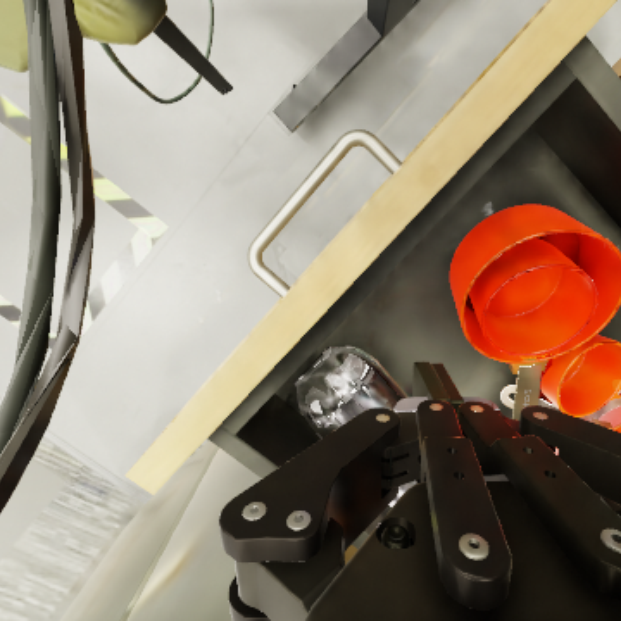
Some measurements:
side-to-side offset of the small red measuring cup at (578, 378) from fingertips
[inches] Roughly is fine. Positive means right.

5

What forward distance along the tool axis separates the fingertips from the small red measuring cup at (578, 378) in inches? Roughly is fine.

4

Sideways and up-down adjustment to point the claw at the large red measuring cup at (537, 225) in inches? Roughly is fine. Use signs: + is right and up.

(2, 3)

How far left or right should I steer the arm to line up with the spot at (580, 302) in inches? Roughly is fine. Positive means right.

4

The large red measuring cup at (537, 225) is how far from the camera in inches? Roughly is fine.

8

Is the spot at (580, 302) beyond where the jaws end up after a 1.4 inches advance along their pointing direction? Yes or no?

yes

